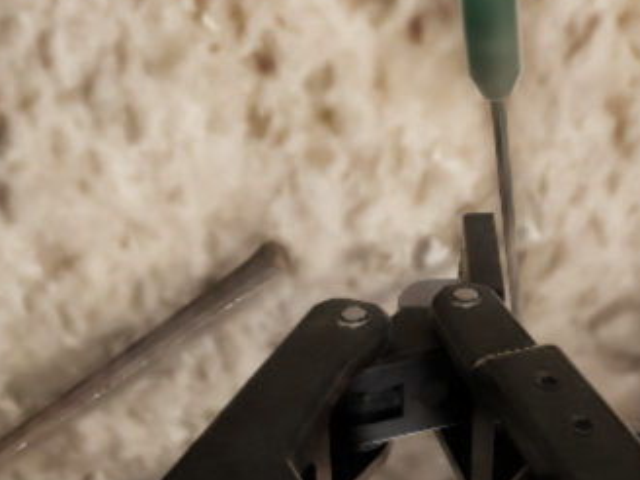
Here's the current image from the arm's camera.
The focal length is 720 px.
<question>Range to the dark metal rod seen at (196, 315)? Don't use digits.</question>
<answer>four hundred twenty-two millimetres</answer>
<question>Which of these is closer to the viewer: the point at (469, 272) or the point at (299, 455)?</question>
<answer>the point at (299, 455)</answer>
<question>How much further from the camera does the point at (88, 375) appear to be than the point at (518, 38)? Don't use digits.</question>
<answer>one hundred seventy-one millimetres</answer>
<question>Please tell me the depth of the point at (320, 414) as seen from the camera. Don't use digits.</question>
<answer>ninety-nine millimetres</answer>
